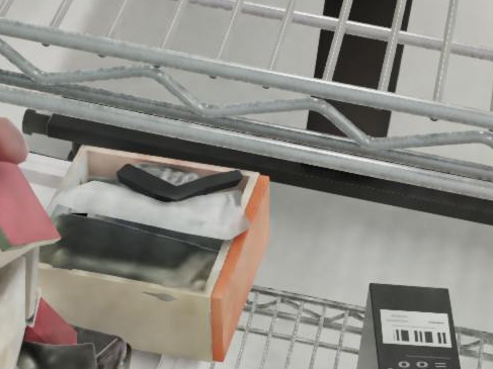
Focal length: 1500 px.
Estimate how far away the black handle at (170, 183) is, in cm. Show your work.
Actual size ≈ 7.8 cm
Edges: (118, 181), (231, 187)
Apparent size = √((231 − 118)² + (187 − 181)²) = 113 px
Depth = focal length × actual size / apparent size = 1500 × 7.8 / 113 = 103.5 cm
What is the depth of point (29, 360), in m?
0.859
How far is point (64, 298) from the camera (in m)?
0.982
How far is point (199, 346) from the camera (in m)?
0.982
